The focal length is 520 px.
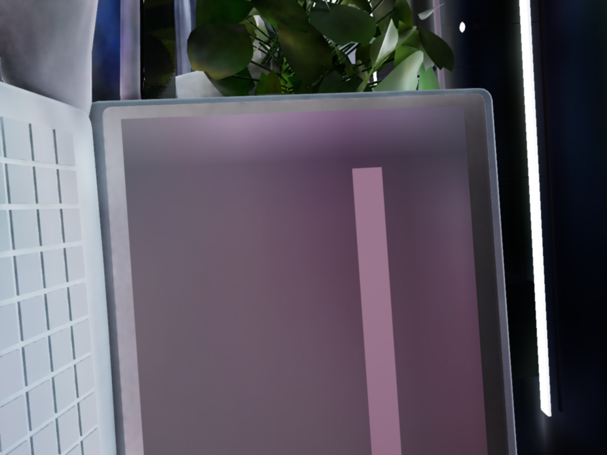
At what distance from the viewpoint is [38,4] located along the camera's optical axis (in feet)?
0.763

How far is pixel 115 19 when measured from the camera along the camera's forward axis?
338 millimetres

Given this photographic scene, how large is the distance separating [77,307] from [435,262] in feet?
0.657

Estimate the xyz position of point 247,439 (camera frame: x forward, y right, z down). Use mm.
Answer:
(299, -32, 122)

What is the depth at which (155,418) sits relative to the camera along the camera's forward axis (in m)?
0.293

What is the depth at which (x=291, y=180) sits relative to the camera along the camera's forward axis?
0.997 feet

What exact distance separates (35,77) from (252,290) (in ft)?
0.509

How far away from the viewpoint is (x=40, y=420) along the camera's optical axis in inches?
8.80

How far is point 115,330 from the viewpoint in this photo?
29.1 cm

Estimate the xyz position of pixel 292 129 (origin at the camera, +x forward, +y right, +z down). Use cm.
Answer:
(30.4, -0.6, -5.7)

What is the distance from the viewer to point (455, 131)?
31.7cm

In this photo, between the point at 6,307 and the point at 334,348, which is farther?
the point at 334,348

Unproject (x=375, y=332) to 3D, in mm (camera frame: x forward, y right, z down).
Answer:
(309, 43, 62)

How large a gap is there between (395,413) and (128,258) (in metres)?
0.180

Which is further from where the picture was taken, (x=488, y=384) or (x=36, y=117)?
(x=488, y=384)

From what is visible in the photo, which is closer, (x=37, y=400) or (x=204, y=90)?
(x=37, y=400)

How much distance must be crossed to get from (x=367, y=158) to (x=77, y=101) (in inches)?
6.37

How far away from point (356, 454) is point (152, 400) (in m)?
0.122

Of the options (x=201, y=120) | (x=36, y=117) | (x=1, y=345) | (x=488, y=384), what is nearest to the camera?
(x=1, y=345)

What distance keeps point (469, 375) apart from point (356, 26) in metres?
0.260

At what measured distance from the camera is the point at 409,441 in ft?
1.021

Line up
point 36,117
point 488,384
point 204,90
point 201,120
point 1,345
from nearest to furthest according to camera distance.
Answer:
point 1,345, point 36,117, point 201,120, point 488,384, point 204,90

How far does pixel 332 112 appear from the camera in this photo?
0.307m
